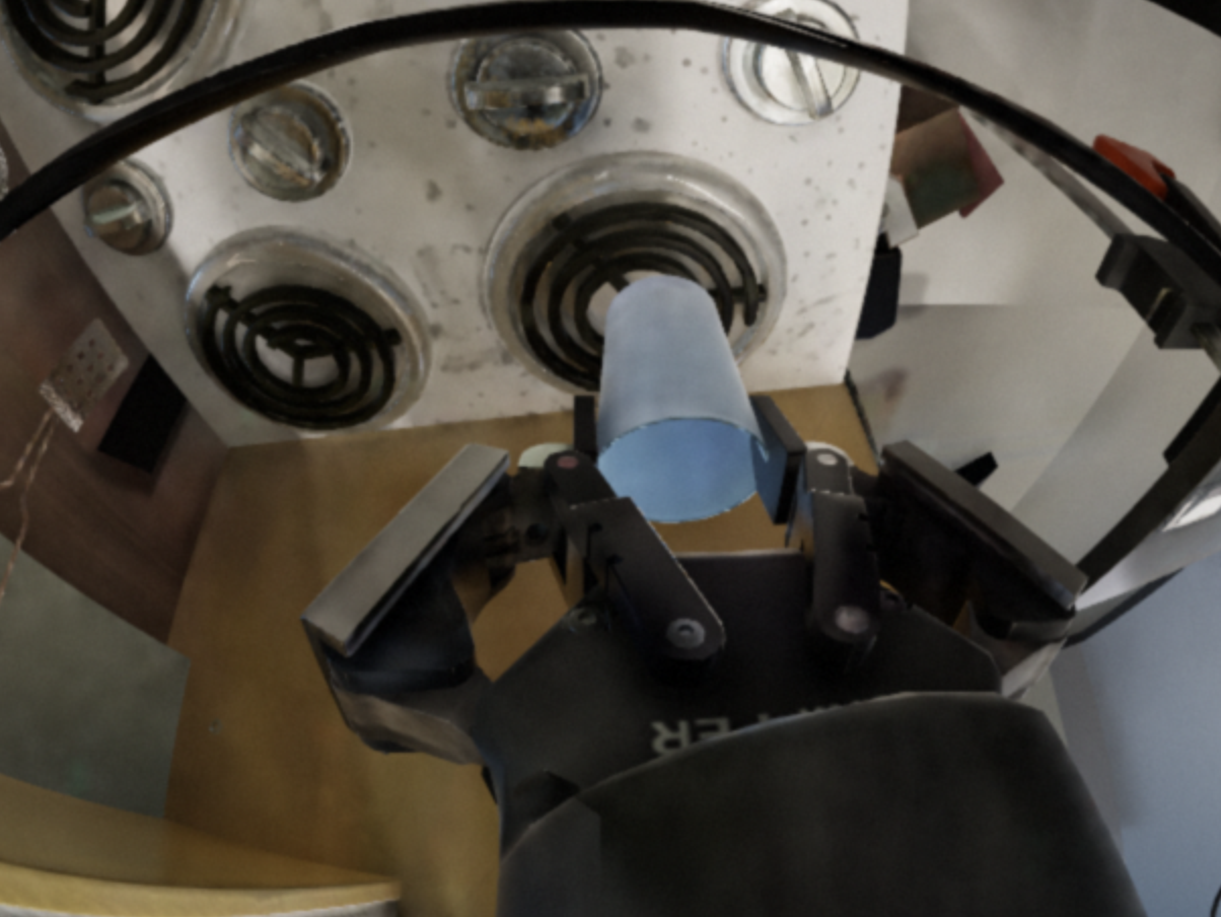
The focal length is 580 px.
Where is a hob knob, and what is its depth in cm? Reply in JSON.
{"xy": [289, 138], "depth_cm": 17.9}
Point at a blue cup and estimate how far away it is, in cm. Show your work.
Position in the image: (676, 429)
Opposite edges: (622, 290), (704, 519)
Apparent size = sqrt((704 - 622)**2 + (519 - 290)**2) = 243 px
Real size ~ 7.6 cm
Distance from the camera = focal length * real size / apparent size = 580 * 7.6 / 243 = 18.1 cm
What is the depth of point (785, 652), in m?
0.078
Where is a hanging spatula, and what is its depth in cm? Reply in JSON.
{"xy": [51, 390], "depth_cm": 15.6}
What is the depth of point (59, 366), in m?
0.159
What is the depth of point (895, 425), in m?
1.217
